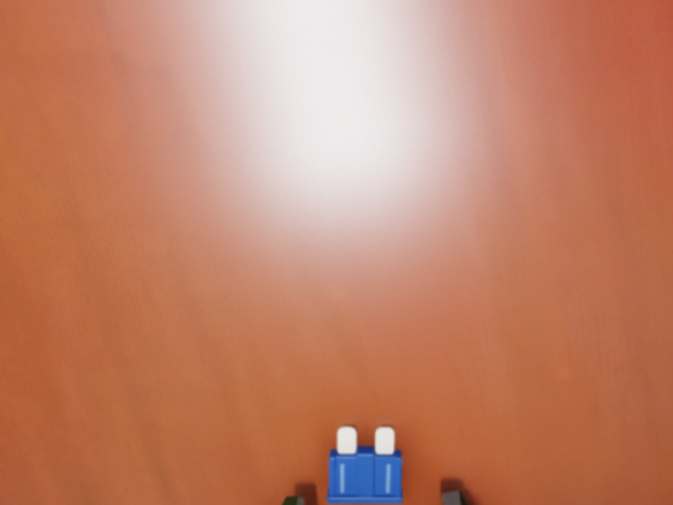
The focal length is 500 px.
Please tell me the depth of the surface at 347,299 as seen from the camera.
0.124 m.
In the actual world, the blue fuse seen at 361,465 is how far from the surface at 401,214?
0.064 m.
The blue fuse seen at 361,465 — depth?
0.125 m.
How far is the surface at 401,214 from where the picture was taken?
0.120 m.
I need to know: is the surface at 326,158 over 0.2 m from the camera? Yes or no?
No.
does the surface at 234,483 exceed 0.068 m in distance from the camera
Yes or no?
Yes.
